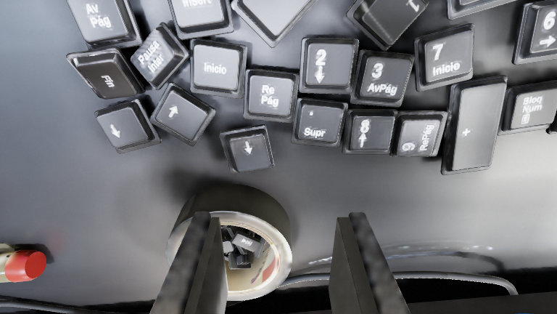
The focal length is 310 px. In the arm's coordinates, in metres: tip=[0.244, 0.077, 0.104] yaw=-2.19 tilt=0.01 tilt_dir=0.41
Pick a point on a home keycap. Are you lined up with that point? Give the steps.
Home keycap: pixel (226, 77)
Where the gripper would land: (280, 168)
Gap right in the picture: about -0.017 m
Gap up in the picture: about 0.039 m
Picture right, in the arm's axes = (cos(yaw), sin(yaw)) = (cos(-2.19), sin(-2.19)) = (-0.580, -0.814)
Picture up, in the arm's axes = (-sin(yaw), cos(yaw)) = (0.814, -0.580)
Move = gap right * picture right + gap up * picture up = -0.017 * (-0.580, -0.814) + 0.039 * (0.814, -0.580) = (0.042, -0.009) m
New position = tip + move = (0.244, 0.077) + (0.042, -0.009) = (0.286, 0.068) m
Distance to move = sqrt(0.042^2 + (-0.009)^2) = 0.043 m
Lined up (within 0.02 m)? 0.043 >= 0.02, so no
